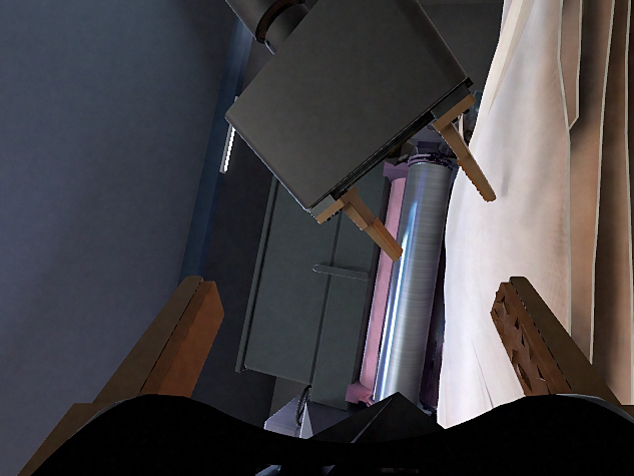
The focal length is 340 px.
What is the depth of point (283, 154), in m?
0.240
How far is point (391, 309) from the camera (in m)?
1.530
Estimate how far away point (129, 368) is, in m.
0.064
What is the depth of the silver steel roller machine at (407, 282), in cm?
146.8
